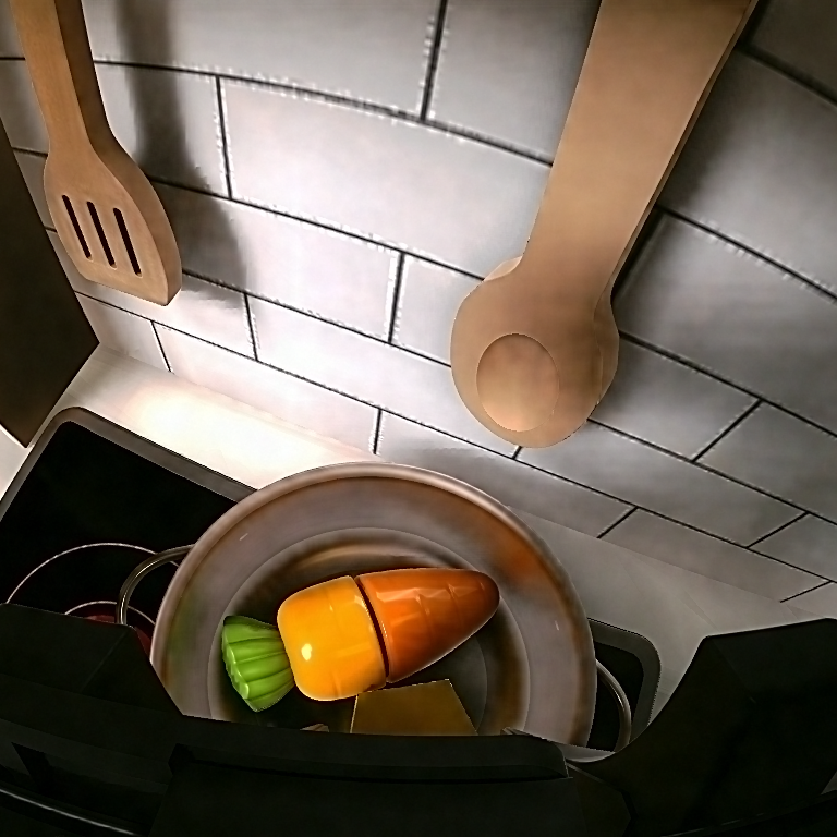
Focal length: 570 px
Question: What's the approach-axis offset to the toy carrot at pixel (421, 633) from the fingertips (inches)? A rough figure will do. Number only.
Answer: 1

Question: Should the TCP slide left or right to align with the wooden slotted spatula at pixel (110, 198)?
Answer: left

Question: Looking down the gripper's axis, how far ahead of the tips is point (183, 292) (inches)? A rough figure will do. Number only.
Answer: 3

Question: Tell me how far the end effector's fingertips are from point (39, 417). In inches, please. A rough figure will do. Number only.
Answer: 8

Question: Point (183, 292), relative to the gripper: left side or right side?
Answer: left

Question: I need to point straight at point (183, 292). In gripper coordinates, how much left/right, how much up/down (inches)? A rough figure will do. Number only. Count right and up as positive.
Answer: (-3, 5)

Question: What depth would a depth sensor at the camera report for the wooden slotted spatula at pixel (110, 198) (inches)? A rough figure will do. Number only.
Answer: 5

